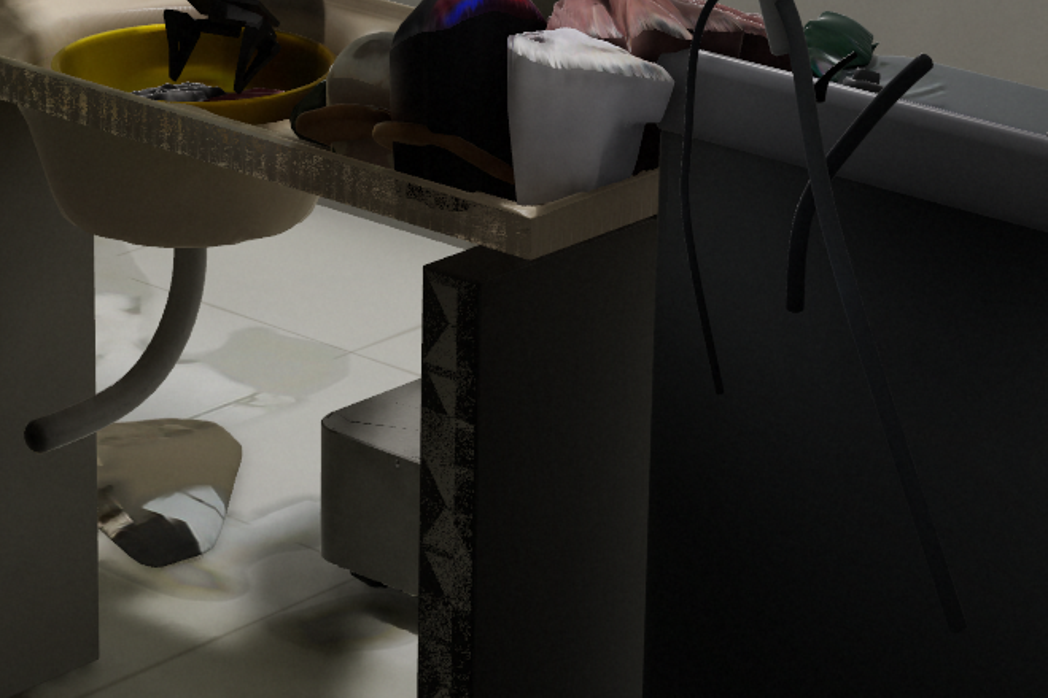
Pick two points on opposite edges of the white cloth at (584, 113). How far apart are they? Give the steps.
Actual span ≈ 16.4 cm
Endpoints: (509, 121), (666, 105)
Span in pixels = √((666 - 509)² + (121 - 105)²) = 158 px
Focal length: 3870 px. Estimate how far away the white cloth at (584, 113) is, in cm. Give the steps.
Depth = focal length · actual span / span in pixels = 3870 · 16.4 / 158 = 401.7 cm
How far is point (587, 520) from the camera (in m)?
4.139
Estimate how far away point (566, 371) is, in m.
4.057
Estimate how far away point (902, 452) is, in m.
3.648
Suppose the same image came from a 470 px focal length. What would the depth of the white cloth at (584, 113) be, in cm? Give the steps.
Depth = focal length · actual span / span in pixels = 470 · 16.4 / 158 = 48.8 cm
